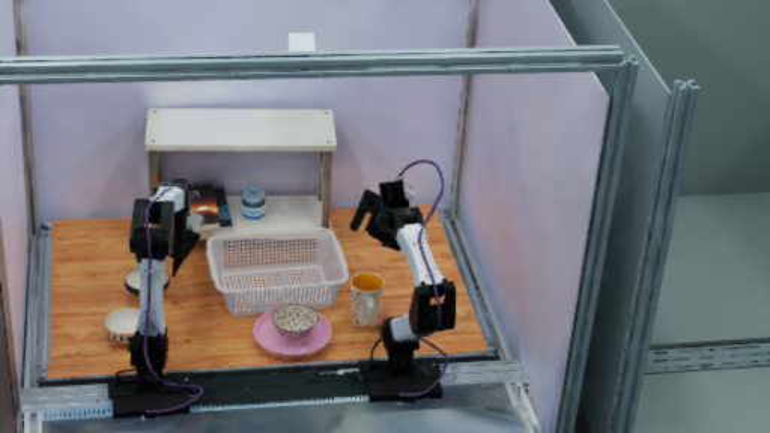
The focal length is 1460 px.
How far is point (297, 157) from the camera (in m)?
4.170
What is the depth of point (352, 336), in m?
3.755
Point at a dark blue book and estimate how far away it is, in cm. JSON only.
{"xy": [218, 197], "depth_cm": 413.2}
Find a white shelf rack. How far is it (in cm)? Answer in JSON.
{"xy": [235, 139], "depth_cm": 388.0}
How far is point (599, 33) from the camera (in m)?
3.404
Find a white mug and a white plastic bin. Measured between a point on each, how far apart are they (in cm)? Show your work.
White mug: at (370, 289), depth ≈ 380.7 cm
White plastic bin: at (327, 233), depth ≈ 396.8 cm
Gap in the image plane ≈ 18.6 cm
Depth gap = 396.8 - 380.7 = 16.1 cm
Straight-line distance = √(gap in the image plane² + depth gap²) = √(18.6² + 16.1²) = 24.6 cm
